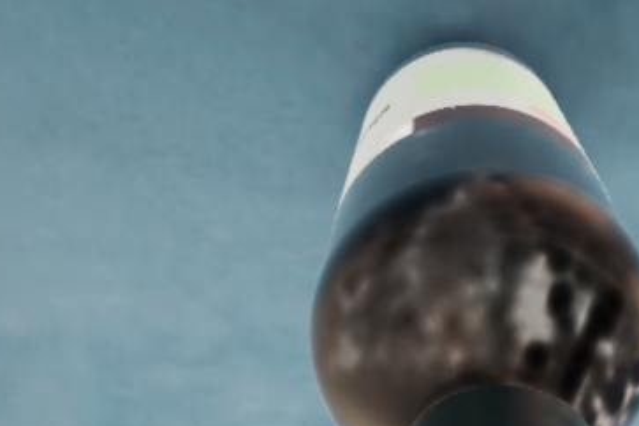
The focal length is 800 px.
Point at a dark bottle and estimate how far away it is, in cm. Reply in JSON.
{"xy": [493, 162], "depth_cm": 14.0}
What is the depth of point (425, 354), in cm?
12.1
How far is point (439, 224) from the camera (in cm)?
12.7
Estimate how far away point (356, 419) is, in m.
0.134
